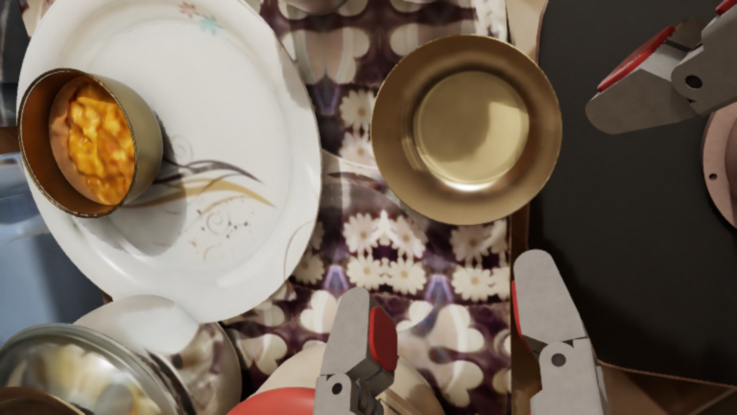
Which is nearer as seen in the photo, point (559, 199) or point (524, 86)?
point (524, 86)

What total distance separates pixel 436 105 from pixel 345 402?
221mm

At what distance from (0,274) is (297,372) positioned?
1.314 feet

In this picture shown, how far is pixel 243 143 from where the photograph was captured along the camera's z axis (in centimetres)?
44.4

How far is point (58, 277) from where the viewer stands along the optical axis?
0.612 metres

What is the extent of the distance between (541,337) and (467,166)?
0.180 m

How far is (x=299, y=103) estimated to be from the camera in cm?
38.8

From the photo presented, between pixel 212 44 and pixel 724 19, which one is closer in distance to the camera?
pixel 724 19

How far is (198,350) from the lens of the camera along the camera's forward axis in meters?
0.446

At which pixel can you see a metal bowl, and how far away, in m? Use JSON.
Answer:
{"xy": [482, 166], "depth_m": 0.388}

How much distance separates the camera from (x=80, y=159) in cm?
46.4

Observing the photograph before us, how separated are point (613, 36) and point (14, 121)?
0.632 meters

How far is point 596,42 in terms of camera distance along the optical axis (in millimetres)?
505

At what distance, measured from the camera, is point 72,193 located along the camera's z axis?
0.476 m

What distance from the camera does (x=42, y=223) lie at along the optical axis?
59.9 centimetres

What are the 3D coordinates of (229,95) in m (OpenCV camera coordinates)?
(-0.114, -0.092, 0.437)

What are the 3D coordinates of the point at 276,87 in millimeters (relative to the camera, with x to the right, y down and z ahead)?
(-70, -91, 405)

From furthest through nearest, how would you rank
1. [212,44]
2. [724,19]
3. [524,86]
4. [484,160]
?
[212,44]
[484,160]
[524,86]
[724,19]
